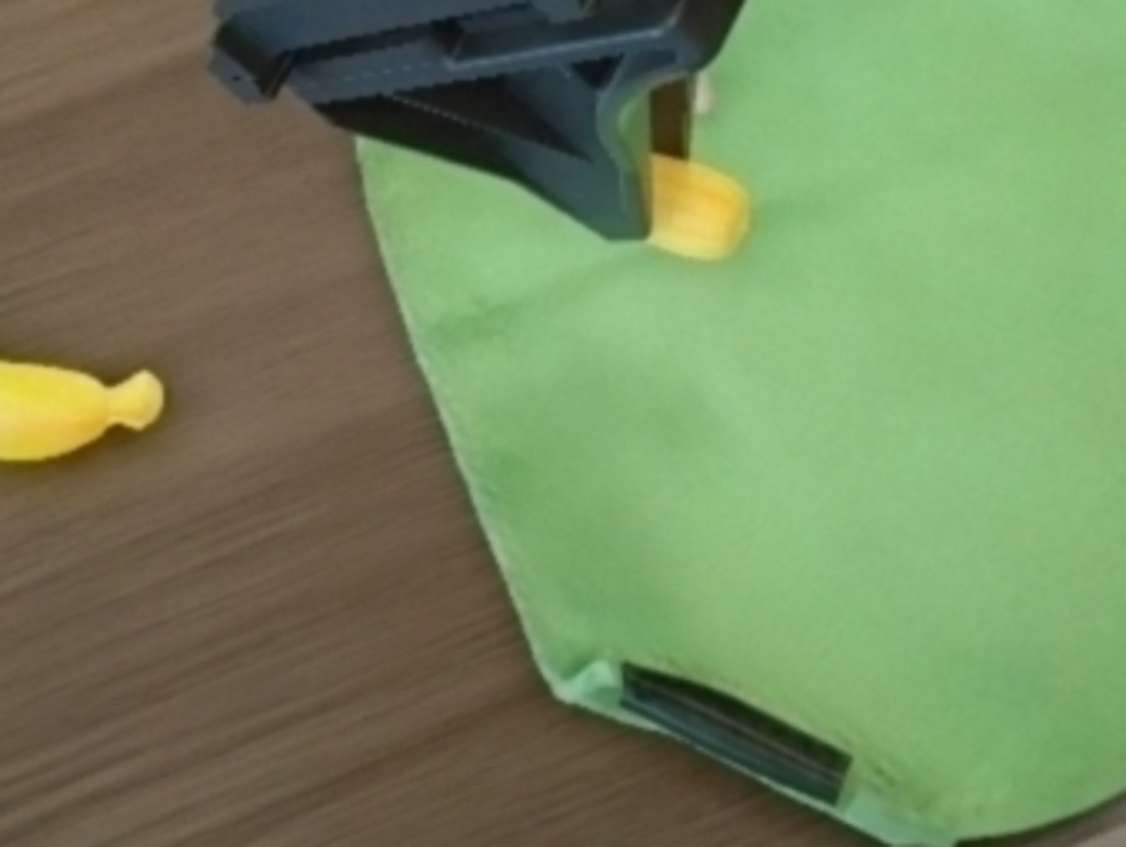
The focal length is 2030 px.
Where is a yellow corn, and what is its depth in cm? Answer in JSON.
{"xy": [681, 221], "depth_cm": 39.7}
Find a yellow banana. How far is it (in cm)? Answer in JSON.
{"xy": [28, 415], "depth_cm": 42.3}
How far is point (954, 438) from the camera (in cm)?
41.9
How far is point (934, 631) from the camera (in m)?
0.398
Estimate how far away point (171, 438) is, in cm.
43.8
